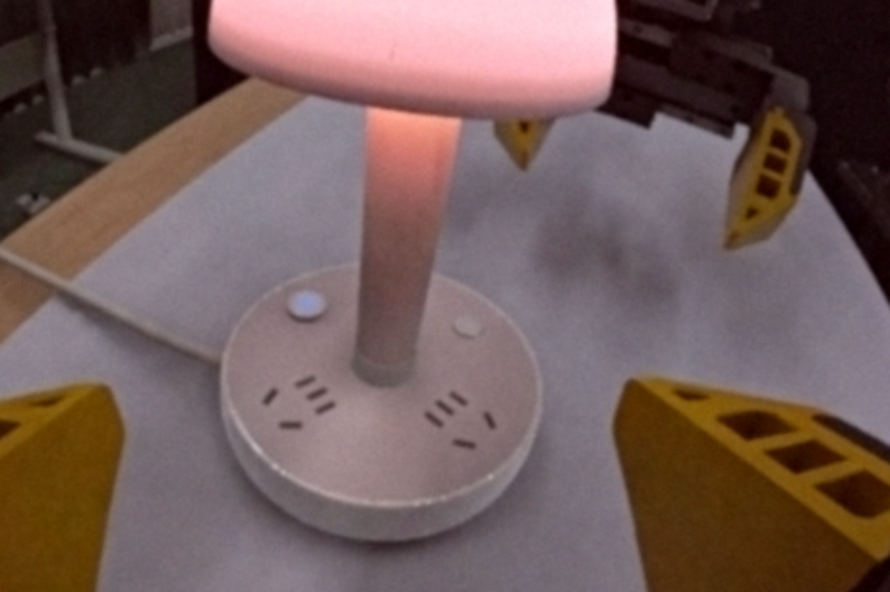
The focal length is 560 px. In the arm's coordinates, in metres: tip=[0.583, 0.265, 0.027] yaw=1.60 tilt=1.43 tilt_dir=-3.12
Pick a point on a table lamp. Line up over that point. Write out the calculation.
Table lamp: pixel (397, 401)
Spot straight below the gripper: (345, 588)
Error right in the image ~ 0.015 m
Error up in the image ~ 0.055 m
Image right, in the arm's axes = (cos(yaw), sin(yaw)) = (cos(1.60), sin(1.60)) = (-0.029, 1.000)
Image up, in the arm's axes = (-sin(yaw), cos(yaw)) = (-1.000, -0.029)
Move = error right * image right + error up * image up = 0.015 * (-0.029, 1.000) + 0.055 * (-1.000, -0.029) = (-0.055, 0.013) m
New position = tip + move = (0.583, 0.265) + (-0.055, 0.013) = (0.528, 0.278) m
Length of the move = sqrt((-0.055)**2 + 0.013**2) = 0.057 m
Lined up already (within 0.02 m)? 0.057 >= 0.02, so no
